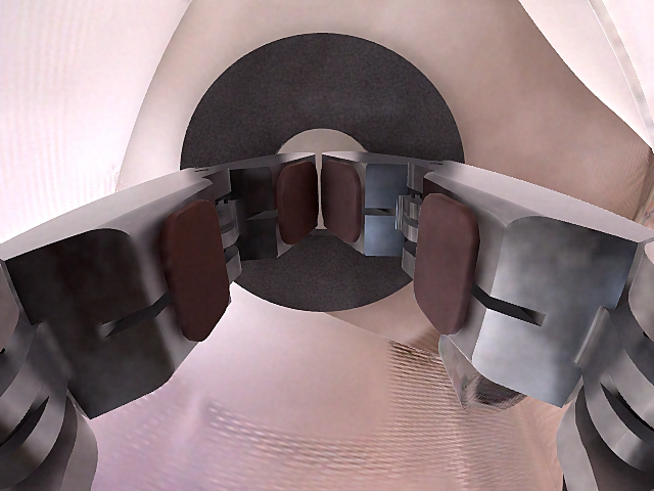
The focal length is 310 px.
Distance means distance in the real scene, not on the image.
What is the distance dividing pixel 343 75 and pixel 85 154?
5.31 inches

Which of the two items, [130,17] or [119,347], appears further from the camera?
[130,17]

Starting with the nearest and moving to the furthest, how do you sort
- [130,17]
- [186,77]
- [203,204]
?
[203,204] → [130,17] → [186,77]

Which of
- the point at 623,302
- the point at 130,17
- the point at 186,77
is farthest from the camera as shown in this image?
the point at 186,77

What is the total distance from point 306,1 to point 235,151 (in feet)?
0.29

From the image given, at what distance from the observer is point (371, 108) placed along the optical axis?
13.2cm

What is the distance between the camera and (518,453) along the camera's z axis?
6.37 inches

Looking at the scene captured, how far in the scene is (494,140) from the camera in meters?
0.15

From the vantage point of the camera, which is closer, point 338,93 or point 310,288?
point 338,93

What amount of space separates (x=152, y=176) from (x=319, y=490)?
182 millimetres

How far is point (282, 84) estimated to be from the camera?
12.7 centimetres

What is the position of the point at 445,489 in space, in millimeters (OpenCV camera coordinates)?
(64, 132, 120)

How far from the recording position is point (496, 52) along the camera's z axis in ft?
0.42

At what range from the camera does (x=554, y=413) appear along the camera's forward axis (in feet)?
0.60

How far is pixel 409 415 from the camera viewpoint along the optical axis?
158mm

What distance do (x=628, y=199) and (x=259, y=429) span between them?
0.30 metres

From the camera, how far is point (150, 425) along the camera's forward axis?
89 millimetres

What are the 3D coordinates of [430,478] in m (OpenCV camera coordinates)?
(0.056, 0.125, 0.124)

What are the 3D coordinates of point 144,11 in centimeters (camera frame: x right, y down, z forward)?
(-8.5, -10.9, 9.4)

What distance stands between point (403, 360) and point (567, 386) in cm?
16.8

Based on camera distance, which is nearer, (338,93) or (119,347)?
(119,347)

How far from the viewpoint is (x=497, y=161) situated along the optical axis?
0.498 ft
